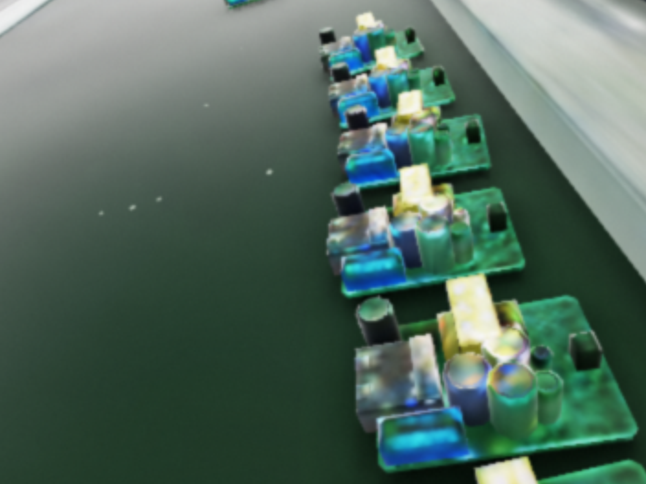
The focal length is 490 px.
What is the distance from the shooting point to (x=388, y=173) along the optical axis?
14.2cm

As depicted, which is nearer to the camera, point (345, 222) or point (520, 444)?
point (520, 444)

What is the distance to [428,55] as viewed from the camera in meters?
0.210

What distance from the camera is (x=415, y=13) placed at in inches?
10.04

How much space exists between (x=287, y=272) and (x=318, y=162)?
0.053m

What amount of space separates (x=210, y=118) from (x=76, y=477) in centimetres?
16.2

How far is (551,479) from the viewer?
70 mm

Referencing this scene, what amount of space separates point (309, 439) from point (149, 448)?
35 mm

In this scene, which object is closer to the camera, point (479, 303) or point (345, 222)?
point (479, 303)

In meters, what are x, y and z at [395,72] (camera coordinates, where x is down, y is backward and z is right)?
(-0.058, -0.169, 0.027)

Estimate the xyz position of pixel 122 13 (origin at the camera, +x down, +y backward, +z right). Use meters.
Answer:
(-0.209, -0.477, -0.180)

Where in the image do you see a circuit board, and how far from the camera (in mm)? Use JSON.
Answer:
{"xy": [446, 378], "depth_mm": 76}

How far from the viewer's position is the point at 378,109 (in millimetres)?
178

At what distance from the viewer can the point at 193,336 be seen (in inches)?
4.84

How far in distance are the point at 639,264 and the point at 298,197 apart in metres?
0.097

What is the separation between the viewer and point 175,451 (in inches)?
3.90

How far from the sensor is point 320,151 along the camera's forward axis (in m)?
0.175
